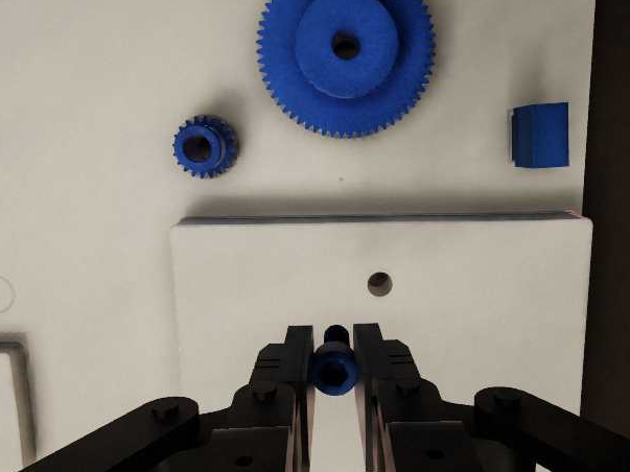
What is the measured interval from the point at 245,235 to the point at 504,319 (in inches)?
3.91

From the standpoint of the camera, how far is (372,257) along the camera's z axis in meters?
0.20

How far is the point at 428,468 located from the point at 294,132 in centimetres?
14.9

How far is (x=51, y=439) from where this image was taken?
228 millimetres

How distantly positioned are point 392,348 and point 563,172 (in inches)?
4.34

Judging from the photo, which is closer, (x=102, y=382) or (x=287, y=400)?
(x=287, y=400)

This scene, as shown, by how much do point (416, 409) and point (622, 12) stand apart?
0.590ft

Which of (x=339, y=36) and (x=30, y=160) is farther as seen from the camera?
(x=30, y=160)

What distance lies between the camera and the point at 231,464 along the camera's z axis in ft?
0.26

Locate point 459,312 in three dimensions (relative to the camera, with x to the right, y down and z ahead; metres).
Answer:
(0.053, 0.028, 0.201)

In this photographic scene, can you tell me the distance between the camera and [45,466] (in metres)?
0.09

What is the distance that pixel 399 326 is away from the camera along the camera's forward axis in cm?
20.3

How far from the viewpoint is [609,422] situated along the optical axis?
0.23m

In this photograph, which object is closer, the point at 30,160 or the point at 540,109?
the point at 540,109

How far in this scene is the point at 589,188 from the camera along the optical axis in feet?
0.70

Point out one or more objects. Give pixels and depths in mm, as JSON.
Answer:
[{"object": "large blue gear", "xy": [311, 42], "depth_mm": 180}, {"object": "small blue fastener", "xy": [334, 381], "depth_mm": 148}, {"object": "blue block", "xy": [533, 142], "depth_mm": 178}]

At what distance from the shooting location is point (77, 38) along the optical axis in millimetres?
201

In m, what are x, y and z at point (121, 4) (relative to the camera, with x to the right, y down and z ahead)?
(-0.068, -0.082, 0.198)
